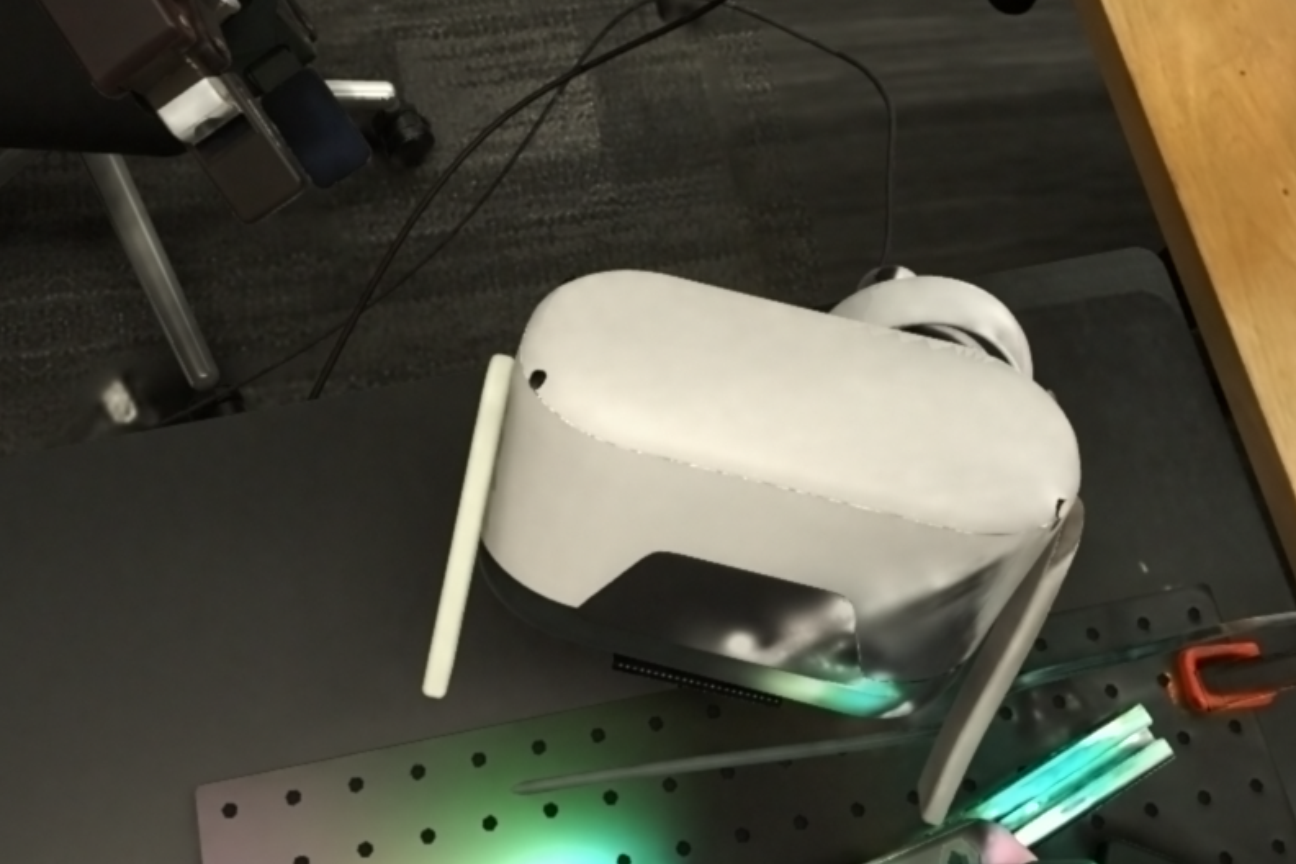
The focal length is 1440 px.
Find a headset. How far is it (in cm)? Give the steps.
Pixel: (753, 555)
Endpoints: (468, 463), (1048, 610)
Size in the image = √((1048 − 468)² + (610 − 463)²) = 598 px
Physical size ≈ 19.4 cm
Depth = focal length × physical size / size in the image = 1440 × 19.4 / 598 = 46.7 cm
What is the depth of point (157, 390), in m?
1.43
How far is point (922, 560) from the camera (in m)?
0.44
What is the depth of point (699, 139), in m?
1.61
